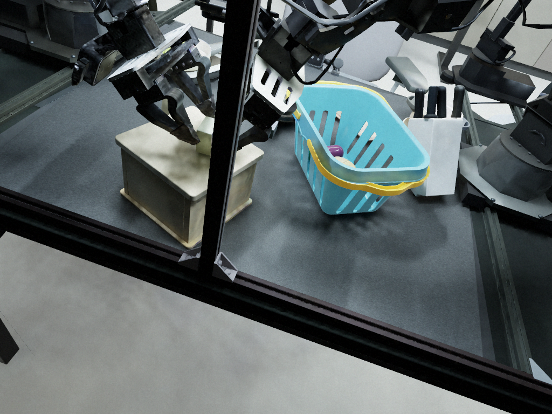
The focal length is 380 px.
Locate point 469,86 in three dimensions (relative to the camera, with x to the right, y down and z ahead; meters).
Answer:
(0.562, -0.350, 1.098)

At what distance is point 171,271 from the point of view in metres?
0.502

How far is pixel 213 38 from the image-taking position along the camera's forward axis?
1038mm

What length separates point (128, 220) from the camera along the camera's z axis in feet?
1.789

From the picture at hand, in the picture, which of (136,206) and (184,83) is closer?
(184,83)

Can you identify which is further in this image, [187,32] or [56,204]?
[56,204]

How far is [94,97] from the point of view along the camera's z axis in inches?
28.95

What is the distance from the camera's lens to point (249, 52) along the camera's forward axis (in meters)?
0.297

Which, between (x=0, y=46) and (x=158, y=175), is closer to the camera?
(x=158, y=175)

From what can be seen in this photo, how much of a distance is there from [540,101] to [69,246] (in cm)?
78.6

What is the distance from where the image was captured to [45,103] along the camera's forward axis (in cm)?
69.3

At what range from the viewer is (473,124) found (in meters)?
0.948

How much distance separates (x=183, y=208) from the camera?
0.489m

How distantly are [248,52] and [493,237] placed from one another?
567 millimetres

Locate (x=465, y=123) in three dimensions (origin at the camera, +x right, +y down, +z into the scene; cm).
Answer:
(44.0, -19.5, 87.9)

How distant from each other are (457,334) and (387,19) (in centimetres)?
41.6

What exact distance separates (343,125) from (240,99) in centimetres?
46.2
